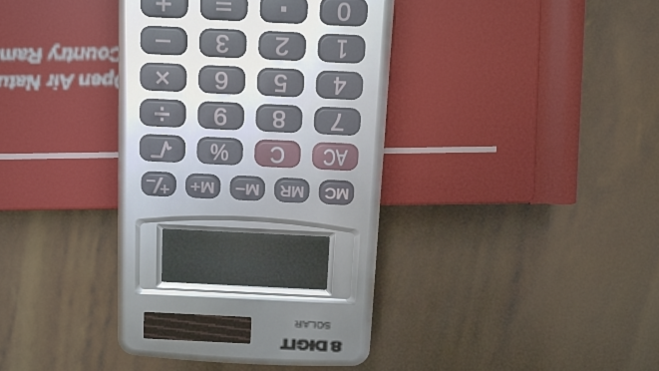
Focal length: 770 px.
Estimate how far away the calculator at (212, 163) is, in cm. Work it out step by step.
Real span ≈ 5.6 cm
Edge pixels: (118, 159), (381, 172)
Span in the image = √((381 − 118)² + (172 − 159)²) = 263 px
Depth = focal length × real span / span in the image = 770 × 5.6 / 263 = 16.4 cm
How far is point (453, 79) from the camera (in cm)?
16.7
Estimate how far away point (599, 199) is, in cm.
21.1
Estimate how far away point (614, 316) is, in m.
0.22
